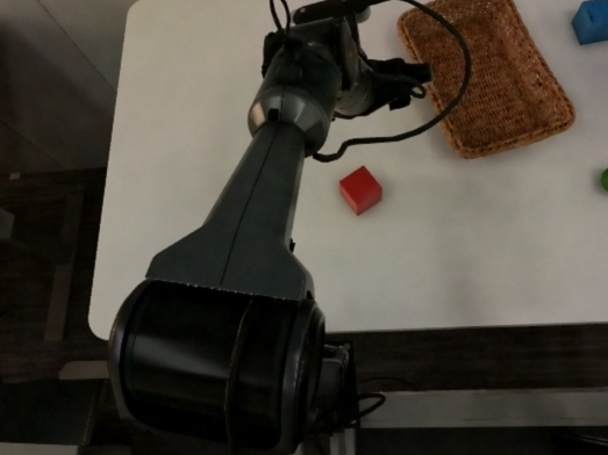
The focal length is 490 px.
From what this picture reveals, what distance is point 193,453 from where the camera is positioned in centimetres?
25.8

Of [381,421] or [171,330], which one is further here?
[381,421]

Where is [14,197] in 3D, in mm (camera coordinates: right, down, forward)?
(-1069, -109, 1757)

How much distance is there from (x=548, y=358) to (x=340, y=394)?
1121 millimetres

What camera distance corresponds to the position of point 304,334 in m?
0.216

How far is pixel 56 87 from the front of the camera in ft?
4.203

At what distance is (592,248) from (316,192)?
0.416 meters

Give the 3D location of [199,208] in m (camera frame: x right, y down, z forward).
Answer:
(-0.178, -0.033, 0.819)

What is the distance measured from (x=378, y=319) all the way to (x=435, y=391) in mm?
307

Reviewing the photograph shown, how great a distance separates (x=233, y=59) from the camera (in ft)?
2.991

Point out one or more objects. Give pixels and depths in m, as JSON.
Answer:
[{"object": "red cube", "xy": [369, 189], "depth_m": 0.740}, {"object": "blue cube", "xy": [594, 20], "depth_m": 0.786}]

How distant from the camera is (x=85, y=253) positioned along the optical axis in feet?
5.409

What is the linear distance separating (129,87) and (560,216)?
2.580ft

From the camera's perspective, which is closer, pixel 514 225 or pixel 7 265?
pixel 514 225

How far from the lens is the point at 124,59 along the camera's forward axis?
3.099ft

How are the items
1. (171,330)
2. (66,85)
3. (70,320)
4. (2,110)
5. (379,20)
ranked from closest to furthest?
(171,330), (379,20), (66,85), (2,110), (70,320)

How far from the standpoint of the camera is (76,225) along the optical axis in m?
1.652

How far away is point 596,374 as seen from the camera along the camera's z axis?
1.349 meters
